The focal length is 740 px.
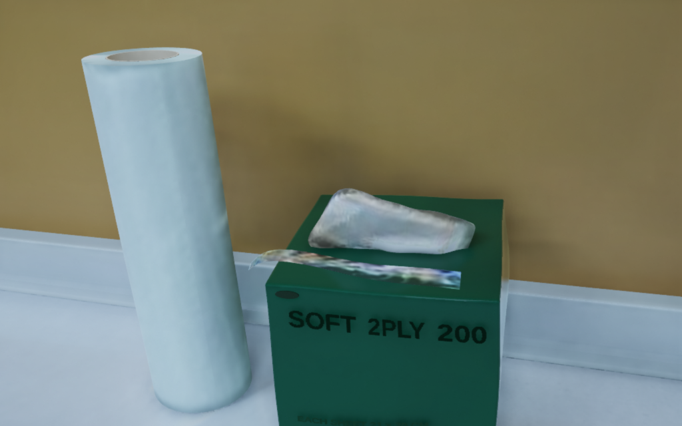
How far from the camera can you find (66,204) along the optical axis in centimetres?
58.8

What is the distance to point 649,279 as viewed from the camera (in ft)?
1.541

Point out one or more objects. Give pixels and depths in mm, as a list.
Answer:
- white paper towel roll [164, 154]: 389 mm

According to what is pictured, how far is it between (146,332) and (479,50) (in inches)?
10.29

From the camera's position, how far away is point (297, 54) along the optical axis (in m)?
0.478

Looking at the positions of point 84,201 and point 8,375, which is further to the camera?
point 84,201

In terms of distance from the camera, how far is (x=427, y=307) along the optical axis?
1.141ft

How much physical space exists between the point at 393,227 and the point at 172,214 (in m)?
0.121

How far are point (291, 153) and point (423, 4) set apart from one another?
0.136 m

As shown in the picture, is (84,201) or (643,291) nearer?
(643,291)

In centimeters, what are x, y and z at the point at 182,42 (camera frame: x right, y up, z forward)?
(-10.7, 11.5, 49.9)

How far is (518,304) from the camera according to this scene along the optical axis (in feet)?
1.568

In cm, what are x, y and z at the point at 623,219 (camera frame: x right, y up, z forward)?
(17.5, -0.4, 45.9)

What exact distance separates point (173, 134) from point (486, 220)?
177mm

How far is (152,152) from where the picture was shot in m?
0.387

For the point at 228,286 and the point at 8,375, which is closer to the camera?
the point at 228,286

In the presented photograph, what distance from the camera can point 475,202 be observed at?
17.15 inches

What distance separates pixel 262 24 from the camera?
476 mm
